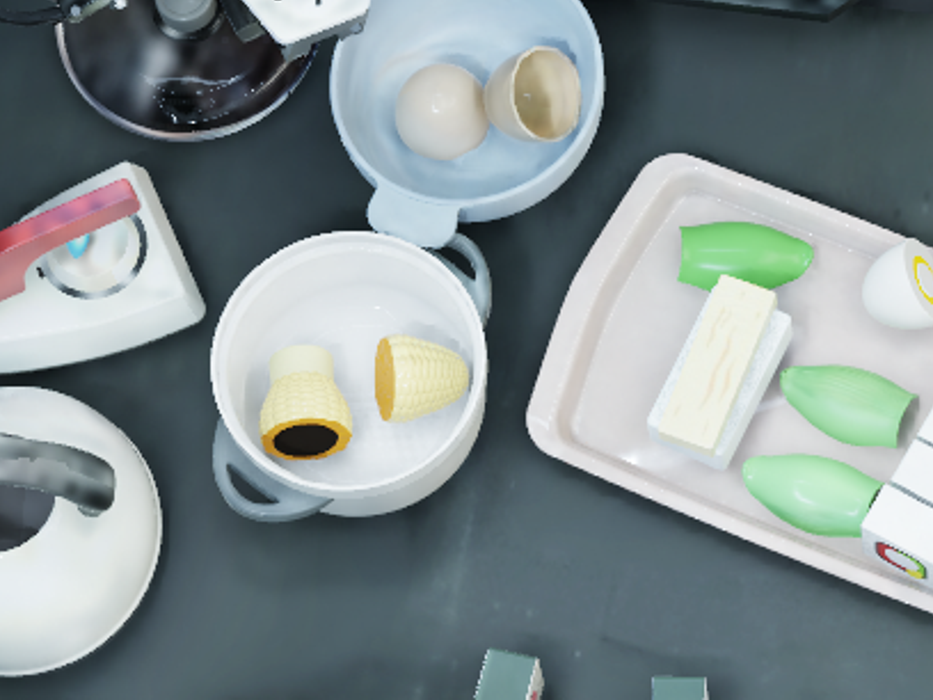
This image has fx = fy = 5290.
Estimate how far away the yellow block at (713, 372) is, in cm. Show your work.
Actual span ≈ 7.7 cm
Edge pixels: (683, 447), (751, 283)
Span in the image = √((751 - 683)² + (447 - 283)²) = 178 px
Depth = focal length · actual span / span in the image = 5290 · 7.7 / 178 = 228.8 cm
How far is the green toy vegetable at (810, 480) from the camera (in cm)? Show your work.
Actual span ≈ 3.3 cm
Edge pixels: (793, 526), (821, 455)
Span in the image = √((821 - 793)² + (526 - 455)²) = 76 px
Depth = focal length · actual span / span in the image = 5290 · 3.3 / 76 = 229.7 cm
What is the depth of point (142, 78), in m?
2.350
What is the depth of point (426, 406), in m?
2.260
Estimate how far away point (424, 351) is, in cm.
226.0
